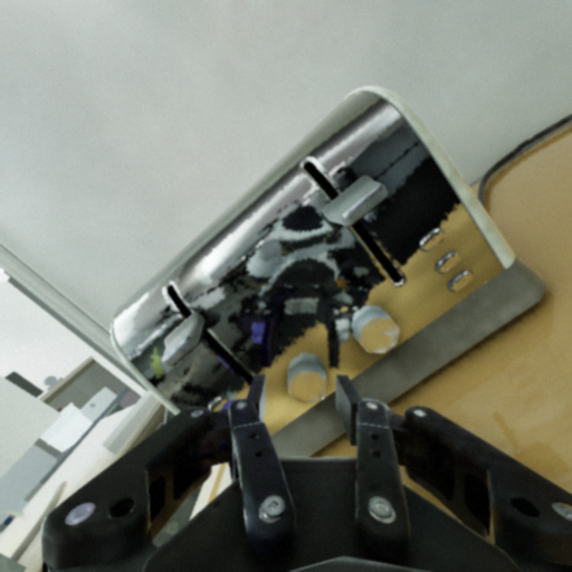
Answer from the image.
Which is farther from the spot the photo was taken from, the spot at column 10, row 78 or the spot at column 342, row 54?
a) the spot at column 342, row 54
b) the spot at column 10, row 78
b
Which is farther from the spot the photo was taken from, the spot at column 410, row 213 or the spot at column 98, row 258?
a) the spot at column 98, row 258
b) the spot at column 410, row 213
a
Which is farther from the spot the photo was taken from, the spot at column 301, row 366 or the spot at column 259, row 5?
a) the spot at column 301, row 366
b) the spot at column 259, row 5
b
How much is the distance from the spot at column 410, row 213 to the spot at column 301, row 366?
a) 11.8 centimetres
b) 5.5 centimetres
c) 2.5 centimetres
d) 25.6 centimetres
a
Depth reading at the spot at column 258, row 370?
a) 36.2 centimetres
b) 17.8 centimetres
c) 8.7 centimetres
b
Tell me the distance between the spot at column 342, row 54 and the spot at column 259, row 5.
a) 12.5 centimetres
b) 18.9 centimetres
a
